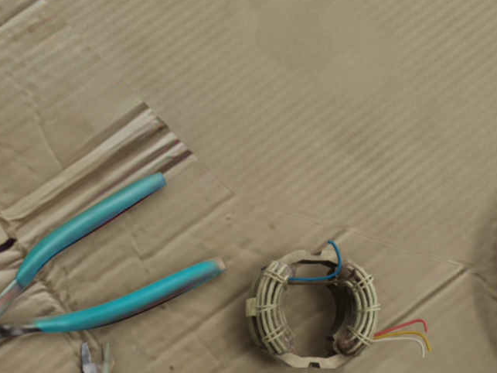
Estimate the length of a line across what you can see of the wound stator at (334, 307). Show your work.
Real size: about 8.5 cm
Opposite edges: (327, 250), (342, 363)
Size in the image = sqrt((342 - 327)^2 + (363 - 250)^2) = 114 px
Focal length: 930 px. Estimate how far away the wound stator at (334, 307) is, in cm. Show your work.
Depth = focal length * real size / size in the image = 930 * 8.5 / 114 = 69.3 cm
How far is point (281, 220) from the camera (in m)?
0.755
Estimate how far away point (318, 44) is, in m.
0.780
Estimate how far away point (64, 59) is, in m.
0.755
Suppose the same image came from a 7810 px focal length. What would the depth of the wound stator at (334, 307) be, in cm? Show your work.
Depth = focal length * real size / size in the image = 7810 * 8.5 / 114 = 582.3 cm
